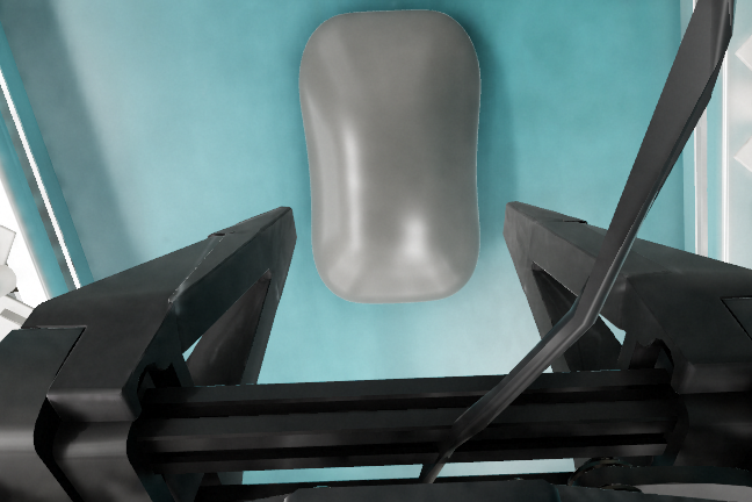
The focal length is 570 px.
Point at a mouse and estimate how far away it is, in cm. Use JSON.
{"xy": [375, 191], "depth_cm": 18.9}
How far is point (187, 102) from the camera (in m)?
0.216
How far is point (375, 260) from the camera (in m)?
0.199
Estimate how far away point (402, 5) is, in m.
0.206
